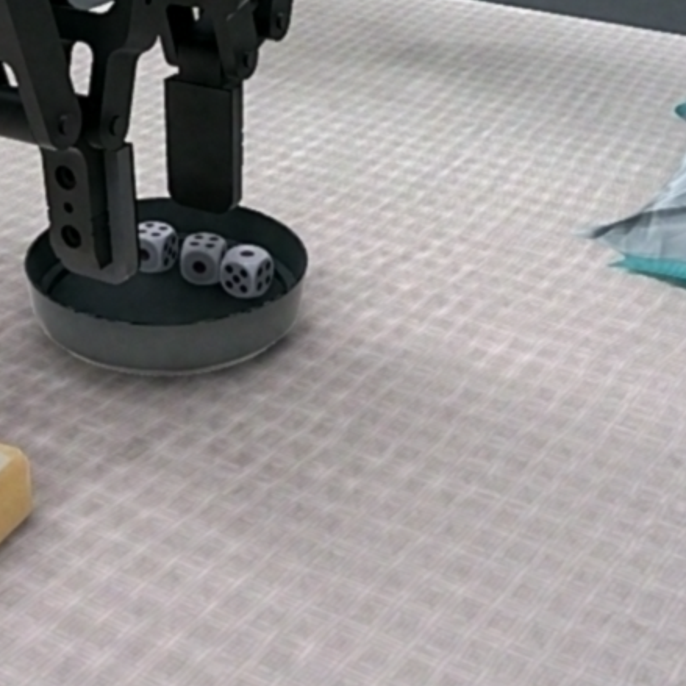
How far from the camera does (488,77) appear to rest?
1.864 ft

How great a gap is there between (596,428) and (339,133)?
213 millimetres

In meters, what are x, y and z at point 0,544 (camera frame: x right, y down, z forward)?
(-0.076, 0.045, 0.277)

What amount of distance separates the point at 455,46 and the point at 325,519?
0.37m

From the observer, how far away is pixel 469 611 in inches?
10.51

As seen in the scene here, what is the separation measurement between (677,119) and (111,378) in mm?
299

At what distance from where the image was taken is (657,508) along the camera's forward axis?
30.1cm

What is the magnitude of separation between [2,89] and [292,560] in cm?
12.5

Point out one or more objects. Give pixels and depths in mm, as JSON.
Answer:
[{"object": "white die", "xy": [247, 280], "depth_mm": 365}]

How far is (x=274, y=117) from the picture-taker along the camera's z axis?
51.2 centimetres

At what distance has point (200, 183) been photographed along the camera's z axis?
1.170ft

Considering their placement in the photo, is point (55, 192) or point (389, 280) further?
point (389, 280)

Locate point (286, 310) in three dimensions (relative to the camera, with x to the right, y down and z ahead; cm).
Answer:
(-1.6, -0.9, 34.6)

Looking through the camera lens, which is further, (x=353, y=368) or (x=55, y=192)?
(x=353, y=368)

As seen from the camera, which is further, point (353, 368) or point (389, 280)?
point (389, 280)

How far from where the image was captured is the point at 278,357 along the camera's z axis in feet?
1.15

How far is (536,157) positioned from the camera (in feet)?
1.60

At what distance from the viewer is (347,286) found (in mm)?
389
